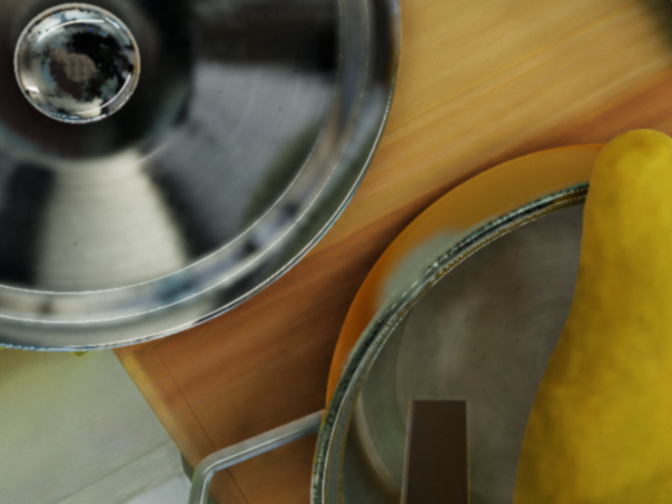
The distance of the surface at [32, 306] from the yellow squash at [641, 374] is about four inches.
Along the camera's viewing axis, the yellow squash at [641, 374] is seven inches out.
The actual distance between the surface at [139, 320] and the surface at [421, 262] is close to two inches.
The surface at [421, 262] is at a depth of eight inches.
